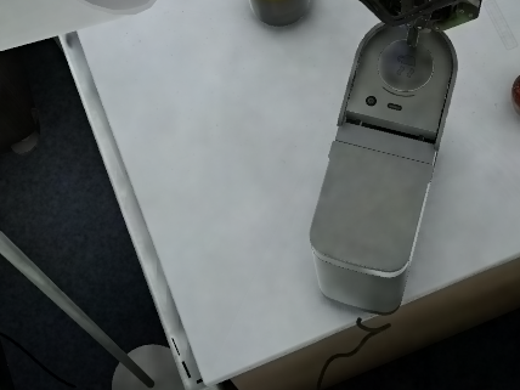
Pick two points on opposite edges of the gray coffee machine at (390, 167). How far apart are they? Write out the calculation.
Actual span ~ 11.2 cm
Edge pixels: (329, 152), (431, 178)
Span in the image = sqrt((431 - 329)**2 + (178 - 152)**2) = 105 px
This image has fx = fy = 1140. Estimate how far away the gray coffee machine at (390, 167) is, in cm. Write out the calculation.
Distance = focal length * actual span / span in the image = 1140 * 11.2 / 105 = 121.6 cm
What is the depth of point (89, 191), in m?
2.242
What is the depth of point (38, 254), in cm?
220.2
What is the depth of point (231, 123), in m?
1.558
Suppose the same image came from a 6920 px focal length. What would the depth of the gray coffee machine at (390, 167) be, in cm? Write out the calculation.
Distance = focal length * actual span / span in the image = 6920 * 11.2 / 105 = 738.1 cm
